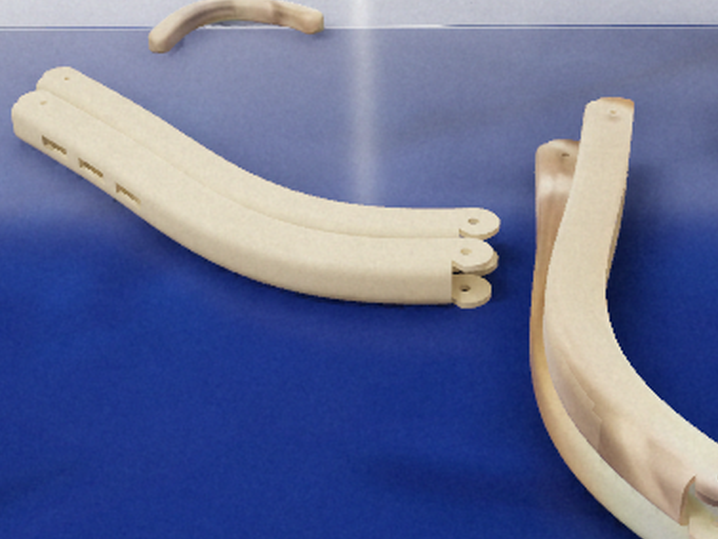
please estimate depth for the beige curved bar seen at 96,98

Roughly 340 mm

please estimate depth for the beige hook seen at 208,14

Roughly 399 mm

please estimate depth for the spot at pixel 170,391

Roughly 262 mm

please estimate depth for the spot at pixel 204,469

Roughly 244 mm

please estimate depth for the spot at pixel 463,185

Roughly 323 mm

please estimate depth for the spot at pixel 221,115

Roughly 354 mm

